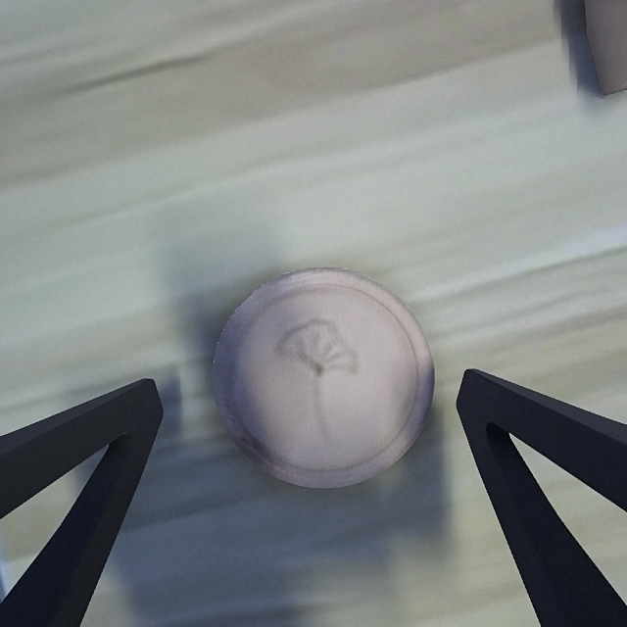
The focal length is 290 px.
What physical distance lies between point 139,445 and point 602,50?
20.2 centimetres

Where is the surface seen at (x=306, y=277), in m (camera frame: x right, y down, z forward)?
(-0.003, -0.012, 0.101)

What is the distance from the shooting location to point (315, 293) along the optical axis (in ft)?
0.34

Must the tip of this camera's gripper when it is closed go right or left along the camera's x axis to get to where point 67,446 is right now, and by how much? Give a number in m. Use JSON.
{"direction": "left", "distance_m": 0.045}

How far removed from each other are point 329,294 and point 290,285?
0.046 feet

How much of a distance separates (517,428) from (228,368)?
84 mm

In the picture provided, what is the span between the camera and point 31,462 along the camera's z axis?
48mm

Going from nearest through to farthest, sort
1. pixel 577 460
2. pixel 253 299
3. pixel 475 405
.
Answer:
pixel 577 460 → pixel 475 405 → pixel 253 299

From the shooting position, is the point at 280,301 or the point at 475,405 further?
the point at 280,301

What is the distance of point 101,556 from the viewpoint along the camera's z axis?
0.06 m

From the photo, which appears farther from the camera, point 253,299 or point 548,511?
point 253,299

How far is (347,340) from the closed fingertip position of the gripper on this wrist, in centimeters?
2.5

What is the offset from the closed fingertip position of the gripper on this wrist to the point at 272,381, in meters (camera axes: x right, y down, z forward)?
(-0.013, 0.001, 0.016)

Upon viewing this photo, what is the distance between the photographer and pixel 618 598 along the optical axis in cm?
5.3

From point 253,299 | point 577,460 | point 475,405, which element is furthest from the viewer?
point 253,299

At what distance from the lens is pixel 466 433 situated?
0.08 m

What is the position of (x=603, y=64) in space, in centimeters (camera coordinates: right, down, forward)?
(10.6, -9.1, 10.6)

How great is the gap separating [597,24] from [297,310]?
0.491 ft

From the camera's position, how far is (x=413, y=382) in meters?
0.10

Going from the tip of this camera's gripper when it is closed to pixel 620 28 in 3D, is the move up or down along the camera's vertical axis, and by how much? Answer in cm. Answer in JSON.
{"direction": "up", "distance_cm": 12.0}

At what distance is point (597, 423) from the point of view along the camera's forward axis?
0.05 m

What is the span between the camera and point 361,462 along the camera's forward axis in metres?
0.10

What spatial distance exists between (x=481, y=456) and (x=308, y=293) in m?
0.07

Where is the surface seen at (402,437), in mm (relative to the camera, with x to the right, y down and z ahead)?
(31, 44, 102)

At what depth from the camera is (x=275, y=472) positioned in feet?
0.34

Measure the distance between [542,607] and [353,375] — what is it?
6.6 cm

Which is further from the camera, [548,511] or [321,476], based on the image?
[321,476]
